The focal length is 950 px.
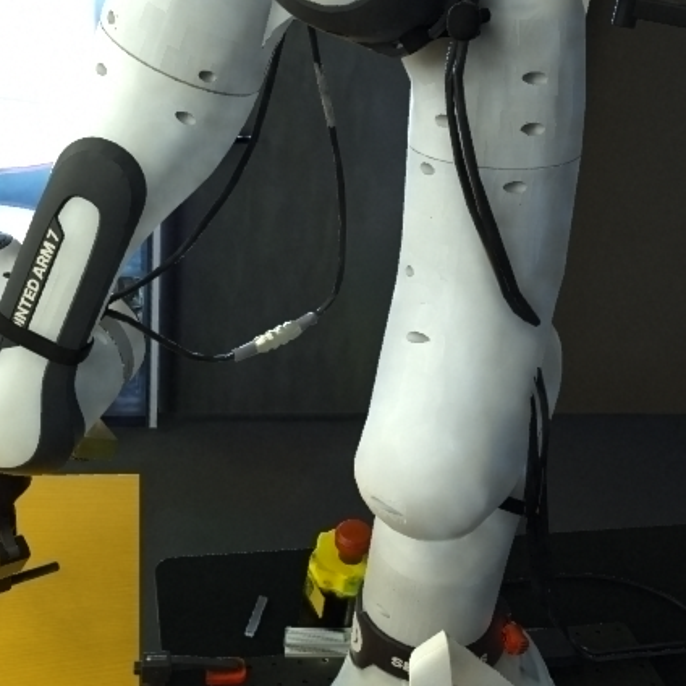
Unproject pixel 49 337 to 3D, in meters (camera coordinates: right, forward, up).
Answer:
(-0.193, 0.630, 0.003)

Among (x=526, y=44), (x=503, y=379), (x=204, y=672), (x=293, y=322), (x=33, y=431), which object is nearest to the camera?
(x=526, y=44)

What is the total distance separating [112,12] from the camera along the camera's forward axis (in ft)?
1.96

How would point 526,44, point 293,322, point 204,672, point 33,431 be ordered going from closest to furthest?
point 526,44
point 33,431
point 293,322
point 204,672

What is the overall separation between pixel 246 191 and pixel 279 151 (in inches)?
5.87

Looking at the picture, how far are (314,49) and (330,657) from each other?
1.905 ft

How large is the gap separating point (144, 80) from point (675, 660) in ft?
2.65

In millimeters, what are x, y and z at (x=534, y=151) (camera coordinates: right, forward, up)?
(112, 559, 112)

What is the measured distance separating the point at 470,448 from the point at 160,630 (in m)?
0.52

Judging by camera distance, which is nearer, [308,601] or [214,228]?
[308,601]

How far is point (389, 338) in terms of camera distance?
0.64 metres

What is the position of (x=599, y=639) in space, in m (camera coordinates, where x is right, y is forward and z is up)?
(0.276, 1.003, -0.319)

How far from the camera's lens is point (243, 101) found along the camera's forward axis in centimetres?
62.5

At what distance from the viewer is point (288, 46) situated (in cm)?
256.6

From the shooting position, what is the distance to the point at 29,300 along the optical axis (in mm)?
622

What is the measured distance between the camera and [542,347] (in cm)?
61.6

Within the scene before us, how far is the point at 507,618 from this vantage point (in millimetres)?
792

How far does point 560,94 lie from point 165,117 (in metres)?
0.24

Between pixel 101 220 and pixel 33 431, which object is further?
pixel 33 431

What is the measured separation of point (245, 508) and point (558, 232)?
86.67 inches

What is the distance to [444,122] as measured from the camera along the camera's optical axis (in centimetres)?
56.9

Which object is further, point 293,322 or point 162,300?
point 162,300

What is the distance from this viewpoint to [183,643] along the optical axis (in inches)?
37.35
